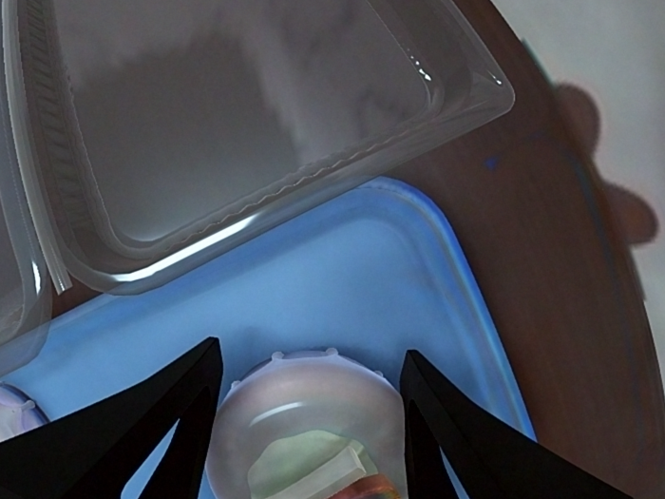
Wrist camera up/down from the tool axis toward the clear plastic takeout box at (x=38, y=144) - up
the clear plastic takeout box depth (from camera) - 3.7 inches
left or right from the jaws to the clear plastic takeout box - left
